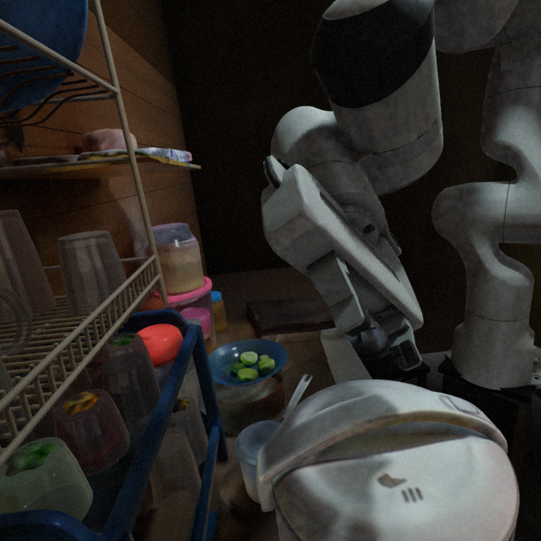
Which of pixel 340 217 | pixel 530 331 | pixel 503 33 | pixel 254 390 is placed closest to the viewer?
pixel 340 217

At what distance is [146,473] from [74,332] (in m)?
0.15

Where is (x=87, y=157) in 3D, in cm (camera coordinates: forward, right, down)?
(54.5, -27.4, -17.0)

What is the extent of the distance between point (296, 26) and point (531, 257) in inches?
65.32

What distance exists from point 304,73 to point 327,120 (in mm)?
1659

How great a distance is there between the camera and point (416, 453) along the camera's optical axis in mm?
345

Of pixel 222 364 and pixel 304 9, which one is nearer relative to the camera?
pixel 222 364

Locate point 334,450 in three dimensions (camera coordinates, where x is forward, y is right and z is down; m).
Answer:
(0.360, 0.067, 0.189)

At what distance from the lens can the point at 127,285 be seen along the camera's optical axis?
15.55 inches

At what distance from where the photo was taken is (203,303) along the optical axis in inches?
41.23

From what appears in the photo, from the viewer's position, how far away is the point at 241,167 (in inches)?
75.79

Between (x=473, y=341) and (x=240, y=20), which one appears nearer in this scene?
(x=473, y=341)

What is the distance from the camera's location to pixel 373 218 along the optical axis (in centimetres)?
31.1

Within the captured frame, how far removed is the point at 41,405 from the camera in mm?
250

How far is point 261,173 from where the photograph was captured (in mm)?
1934

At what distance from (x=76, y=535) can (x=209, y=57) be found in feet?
6.47

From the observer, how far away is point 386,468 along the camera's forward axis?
33.2 centimetres

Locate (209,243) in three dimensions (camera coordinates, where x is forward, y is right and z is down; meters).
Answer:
(2.043, -0.350, -0.155)

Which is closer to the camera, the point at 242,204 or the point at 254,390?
the point at 254,390

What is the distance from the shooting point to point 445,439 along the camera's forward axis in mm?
355

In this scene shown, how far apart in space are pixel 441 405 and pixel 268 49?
188.8 cm

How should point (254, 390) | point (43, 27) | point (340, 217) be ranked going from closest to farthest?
point (340, 217), point (43, 27), point (254, 390)

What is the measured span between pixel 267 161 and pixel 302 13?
189.3 cm
